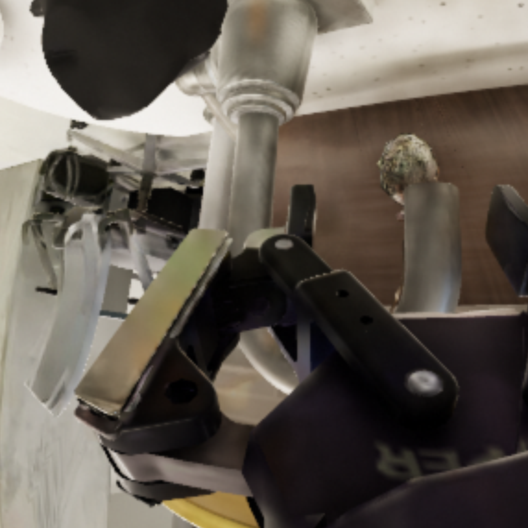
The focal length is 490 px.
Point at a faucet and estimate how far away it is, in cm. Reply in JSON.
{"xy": [436, 222], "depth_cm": 14.7}
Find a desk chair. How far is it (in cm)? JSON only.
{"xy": [61, 372], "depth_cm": 127.3}
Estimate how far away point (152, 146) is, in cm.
165.9
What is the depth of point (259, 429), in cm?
7.4
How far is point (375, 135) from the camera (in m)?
0.343
